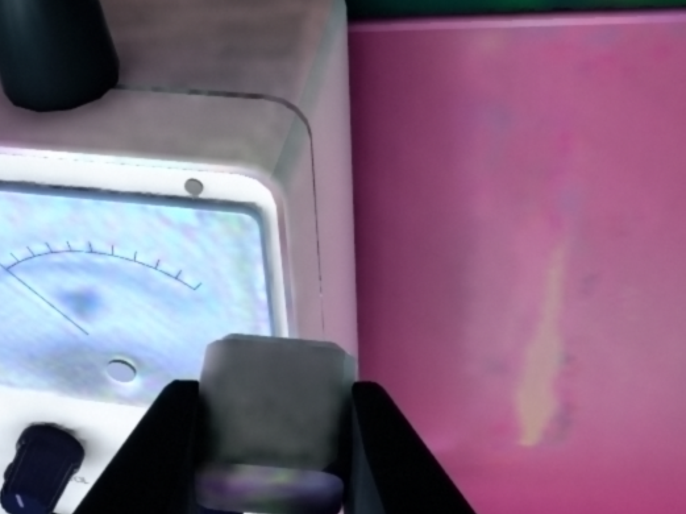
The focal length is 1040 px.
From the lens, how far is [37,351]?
208 mm

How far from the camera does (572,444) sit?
31.1 centimetres

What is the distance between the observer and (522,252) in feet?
0.87

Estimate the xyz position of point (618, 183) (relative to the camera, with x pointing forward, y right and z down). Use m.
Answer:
(0.245, 0.064, -0.017)

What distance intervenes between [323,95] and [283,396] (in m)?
0.11

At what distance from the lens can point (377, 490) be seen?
84mm

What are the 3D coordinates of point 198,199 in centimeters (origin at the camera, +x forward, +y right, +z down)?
(17.7, -2.5, -1.0)

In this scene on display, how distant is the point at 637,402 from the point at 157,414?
223 millimetres

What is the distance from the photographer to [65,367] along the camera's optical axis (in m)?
0.21

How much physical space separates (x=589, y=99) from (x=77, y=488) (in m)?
0.15

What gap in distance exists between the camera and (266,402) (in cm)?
10.2

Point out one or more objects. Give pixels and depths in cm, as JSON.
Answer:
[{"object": "small grey block", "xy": [294, 427], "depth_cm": 10.0}]

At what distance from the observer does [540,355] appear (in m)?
0.29

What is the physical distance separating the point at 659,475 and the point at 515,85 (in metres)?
0.14

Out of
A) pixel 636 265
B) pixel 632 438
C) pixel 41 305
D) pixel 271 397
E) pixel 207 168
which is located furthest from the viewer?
pixel 632 438

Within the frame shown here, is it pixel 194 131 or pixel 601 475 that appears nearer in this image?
pixel 194 131

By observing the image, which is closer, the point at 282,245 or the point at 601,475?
the point at 282,245

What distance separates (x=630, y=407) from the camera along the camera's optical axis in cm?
29.6
